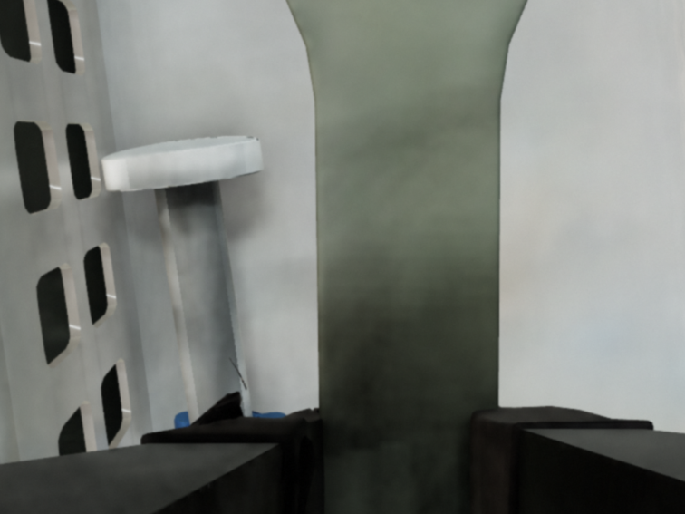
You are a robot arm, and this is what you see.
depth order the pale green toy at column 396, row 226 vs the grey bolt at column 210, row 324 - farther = grey bolt
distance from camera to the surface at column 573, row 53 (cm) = 26.9
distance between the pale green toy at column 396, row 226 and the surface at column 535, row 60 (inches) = 6.6
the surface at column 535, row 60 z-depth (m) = 0.268
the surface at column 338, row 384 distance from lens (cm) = 11.6
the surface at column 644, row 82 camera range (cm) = 27.3
